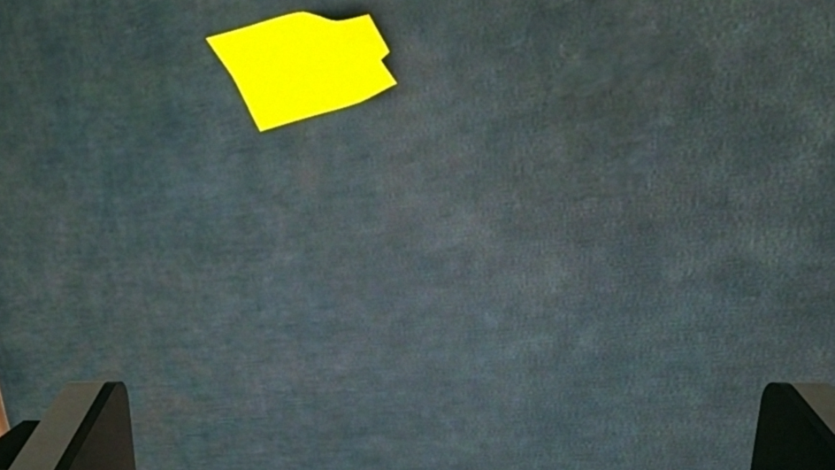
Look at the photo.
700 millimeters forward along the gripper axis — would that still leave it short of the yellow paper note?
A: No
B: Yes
A
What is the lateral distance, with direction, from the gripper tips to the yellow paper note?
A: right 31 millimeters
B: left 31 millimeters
B
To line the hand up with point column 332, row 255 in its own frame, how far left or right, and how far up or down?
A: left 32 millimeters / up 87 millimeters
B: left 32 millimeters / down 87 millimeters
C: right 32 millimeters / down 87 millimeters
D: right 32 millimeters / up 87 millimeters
B
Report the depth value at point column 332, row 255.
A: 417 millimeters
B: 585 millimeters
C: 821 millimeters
A
